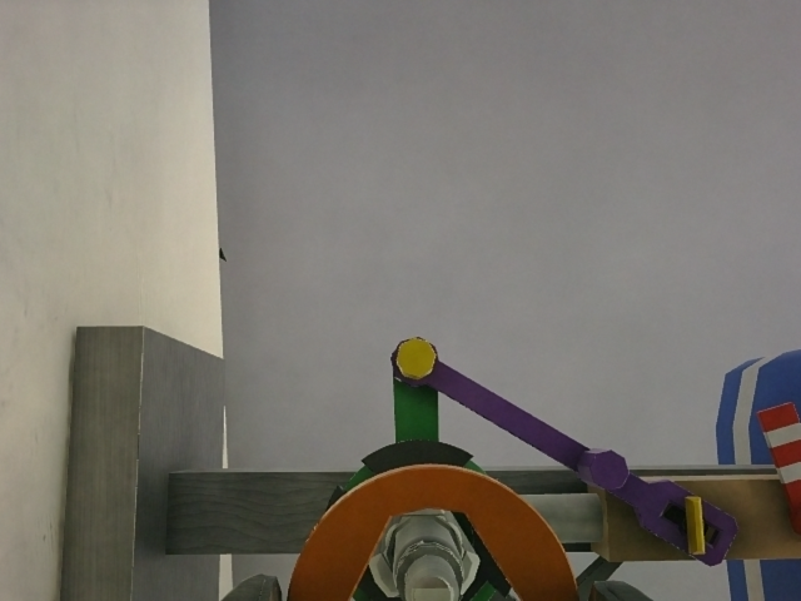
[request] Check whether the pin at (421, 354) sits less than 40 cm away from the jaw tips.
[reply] Yep.
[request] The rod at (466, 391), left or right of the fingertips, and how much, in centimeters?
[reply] 2.0 cm to the right.
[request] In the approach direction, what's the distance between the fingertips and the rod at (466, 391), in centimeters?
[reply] 14.5 cm.
